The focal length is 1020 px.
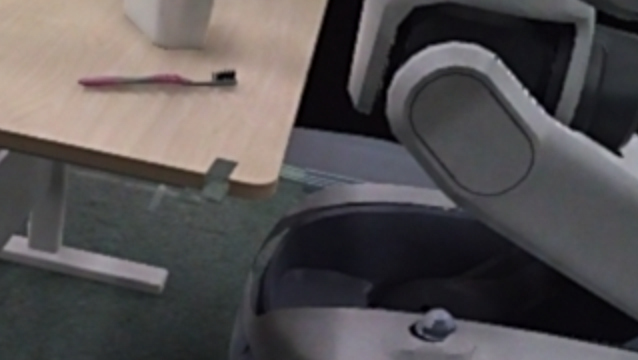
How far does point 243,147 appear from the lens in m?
1.009

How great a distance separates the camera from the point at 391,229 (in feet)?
4.923

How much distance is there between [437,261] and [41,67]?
2.224ft

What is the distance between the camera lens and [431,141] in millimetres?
1150

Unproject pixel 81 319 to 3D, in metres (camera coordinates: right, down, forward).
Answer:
(-0.406, 0.238, 1.702)

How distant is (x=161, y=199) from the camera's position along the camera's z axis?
2.166 m

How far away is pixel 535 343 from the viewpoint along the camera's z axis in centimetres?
121.6

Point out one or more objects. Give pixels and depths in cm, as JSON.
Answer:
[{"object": "white toothbrush holder", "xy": [177, 7], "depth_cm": 120.2}]

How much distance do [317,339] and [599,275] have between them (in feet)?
1.085

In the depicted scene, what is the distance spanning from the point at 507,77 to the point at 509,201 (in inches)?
5.59

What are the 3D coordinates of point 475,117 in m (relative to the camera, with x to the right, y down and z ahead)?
(0.165, -0.067, 1.137)

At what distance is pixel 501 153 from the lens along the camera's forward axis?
1.154 m

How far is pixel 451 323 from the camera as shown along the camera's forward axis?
117.2cm

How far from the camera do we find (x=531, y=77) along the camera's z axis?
3.836 ft

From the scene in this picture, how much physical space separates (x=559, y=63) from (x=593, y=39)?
5.7 cm
